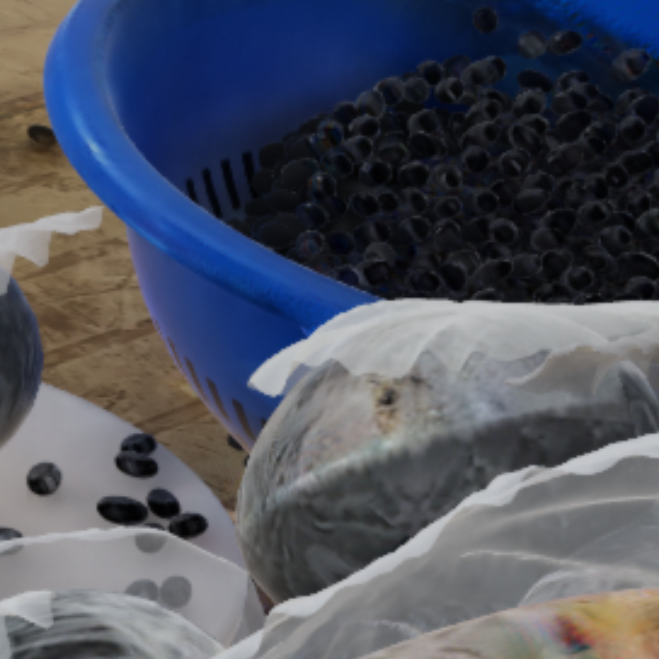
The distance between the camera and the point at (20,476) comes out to 69.9 cm.
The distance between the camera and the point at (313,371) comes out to 57.4 cm.
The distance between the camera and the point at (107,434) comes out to 72.1 cm.
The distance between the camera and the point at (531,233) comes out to 81.7 cm.
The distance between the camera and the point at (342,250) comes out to 79.8 cm.
